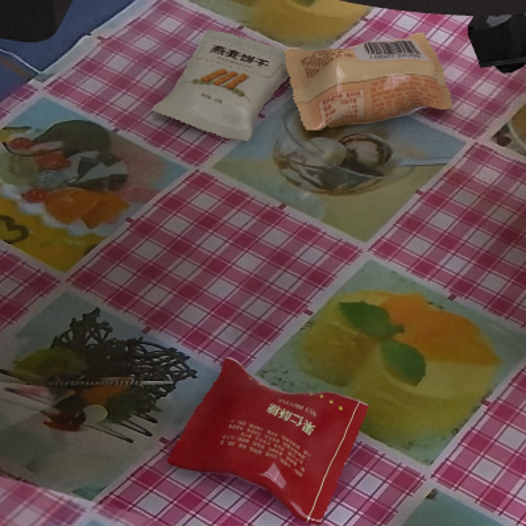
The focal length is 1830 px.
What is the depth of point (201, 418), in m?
0.969
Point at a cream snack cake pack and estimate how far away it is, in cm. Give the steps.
Position in the image: (368, 82)
Edges: (292, 90), (442, 69)
Size in the image = sqrt((442 - 292)**2 + (90 - 69)**2) = 151 px
Actual size ~ 10.0 cm
Depth = focal length * actual size / size in the image = 1830 * 10.0 / 151 = 121.2 cm
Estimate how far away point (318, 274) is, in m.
1.077
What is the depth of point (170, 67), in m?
1.200
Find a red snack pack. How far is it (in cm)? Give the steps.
Position in the image: (297, 456)
Edges: (199, 404), (344, 466)
Size in the image = sqrt((344 - 199)**2 + (466 - 404)**2) = 158 px
Actual size ~ 8.5 cm
Depth = focal length * actual size / size in the image = 1830 * 8.5 / 158 = 98.4 cm
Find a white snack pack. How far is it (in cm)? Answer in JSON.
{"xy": [231, 74], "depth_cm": 117.2}
